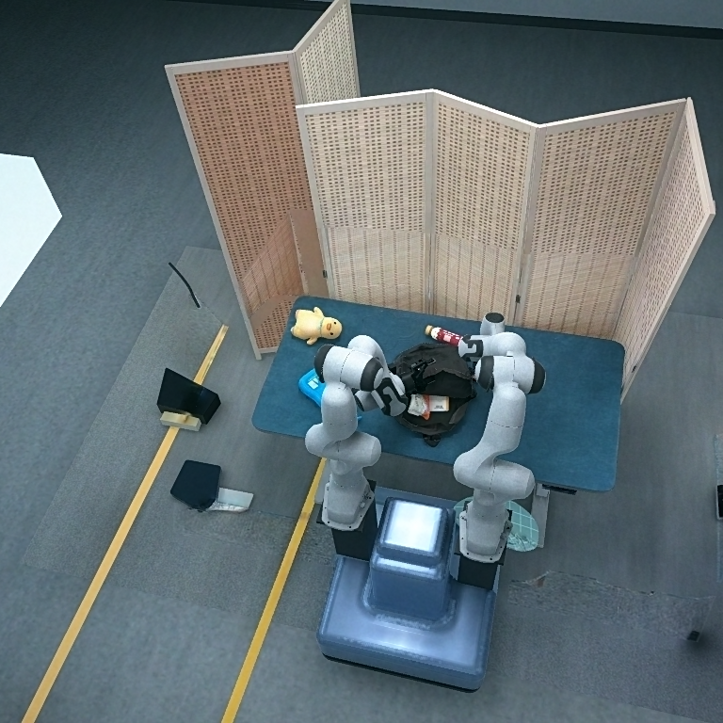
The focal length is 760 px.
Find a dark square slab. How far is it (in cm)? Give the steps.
Location: (204, 496)
Opposite edges: (190, 507), (203, 462)
Span in the image = √((203 - 190)² + (507 - 462)²) = 47 px
Real span ≈ 23.6 cm
Distance from the camera = focal length × real span / span in the image = 760 × 23.6 / 47 = 381.6 cm
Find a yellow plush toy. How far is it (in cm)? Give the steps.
Location: (307, 318)
Opposite edges: (295, 315), (334, 338)
Span in the image = √((334 - 295)² + (338 - 315)²) = 45 px
Real span ≈ 19.4 cm
Distance from the camera = focal length × real span / span in the image = 760 × 19.4 / 45 = 327.6 cm
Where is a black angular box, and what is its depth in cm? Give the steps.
Location: (178, 399)
Opposite edges: (160, 388), (213, 415)
Span in the image = √((213 - 160)² + (415 - 388)²) = 59 px
Real span ≈ 31.5 cm
Distance from the camera = focal length × real span / span in the image = 760 × 31.5 / 59 = 405.8 cm
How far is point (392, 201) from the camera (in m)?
3.047
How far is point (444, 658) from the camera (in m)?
2.863
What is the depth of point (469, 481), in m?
2.411
